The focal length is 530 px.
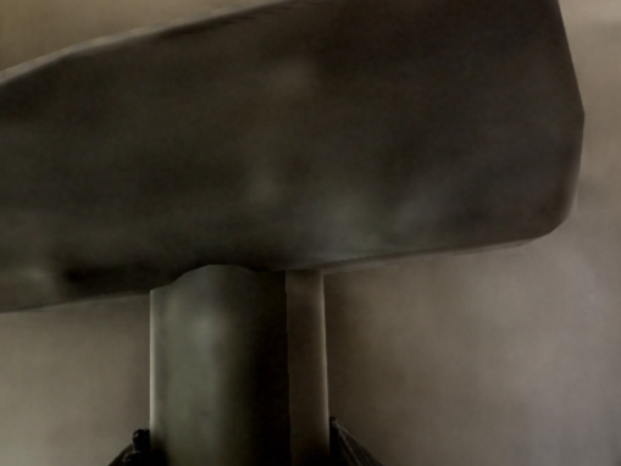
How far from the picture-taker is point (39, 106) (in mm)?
74

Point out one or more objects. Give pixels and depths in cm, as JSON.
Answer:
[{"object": "sledgehammer", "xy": [290, 95], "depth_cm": 6.8}]

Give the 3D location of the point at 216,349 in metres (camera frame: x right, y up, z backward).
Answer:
(-0.013, -0.016, -0.072)

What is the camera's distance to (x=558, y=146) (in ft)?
0.213

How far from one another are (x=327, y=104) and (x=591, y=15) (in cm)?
9.8

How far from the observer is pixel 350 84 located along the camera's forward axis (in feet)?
0.221

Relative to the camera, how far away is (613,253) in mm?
124

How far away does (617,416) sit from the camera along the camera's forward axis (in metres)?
0.120

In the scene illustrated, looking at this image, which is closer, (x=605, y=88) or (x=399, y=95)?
(x=399, y=95)

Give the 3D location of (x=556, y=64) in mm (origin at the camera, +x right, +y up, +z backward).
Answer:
(29, 20, -65)

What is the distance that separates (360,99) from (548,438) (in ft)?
0.301

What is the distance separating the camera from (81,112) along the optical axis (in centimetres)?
7.3

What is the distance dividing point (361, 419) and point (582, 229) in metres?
0.066

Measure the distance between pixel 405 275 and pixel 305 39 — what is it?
6.5 centimetres

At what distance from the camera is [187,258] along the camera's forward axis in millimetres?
72

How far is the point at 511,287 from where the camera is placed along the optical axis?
0.121m

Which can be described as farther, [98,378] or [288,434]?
[98,378]
